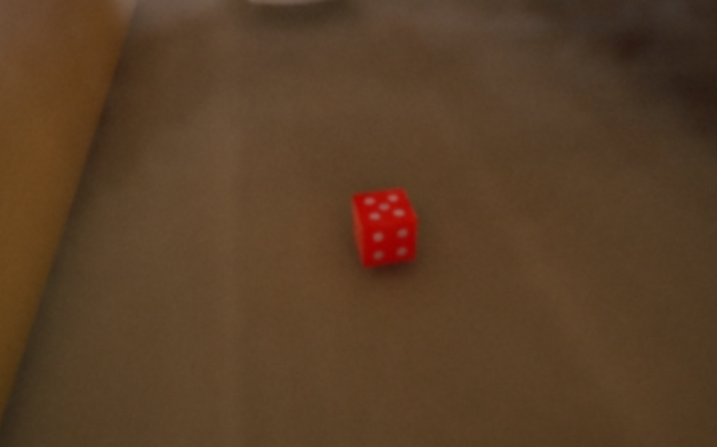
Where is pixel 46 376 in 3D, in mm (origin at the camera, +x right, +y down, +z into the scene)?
(-73, 36, 123)

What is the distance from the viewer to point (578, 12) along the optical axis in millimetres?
314

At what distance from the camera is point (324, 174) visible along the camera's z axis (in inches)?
7.31

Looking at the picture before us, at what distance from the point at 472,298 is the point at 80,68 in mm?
175

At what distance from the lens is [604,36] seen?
0.284 m

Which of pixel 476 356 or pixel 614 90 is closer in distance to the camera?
pixel 476 356

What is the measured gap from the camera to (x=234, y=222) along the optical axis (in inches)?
6.54

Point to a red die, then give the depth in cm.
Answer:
[372, 214], 14.2 cm

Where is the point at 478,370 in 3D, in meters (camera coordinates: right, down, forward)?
(0.029, 0.036, 0.120)

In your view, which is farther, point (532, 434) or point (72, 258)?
point (72, 258)

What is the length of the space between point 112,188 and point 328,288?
0.090 m

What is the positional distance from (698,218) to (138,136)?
0.673 ft

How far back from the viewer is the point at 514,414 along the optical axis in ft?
0.363

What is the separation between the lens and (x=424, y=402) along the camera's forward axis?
11.4 centimetres

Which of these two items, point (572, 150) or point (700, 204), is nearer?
point (700, 204)

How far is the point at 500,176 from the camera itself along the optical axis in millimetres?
182

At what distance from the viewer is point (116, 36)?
272mm

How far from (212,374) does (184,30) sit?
0.231m
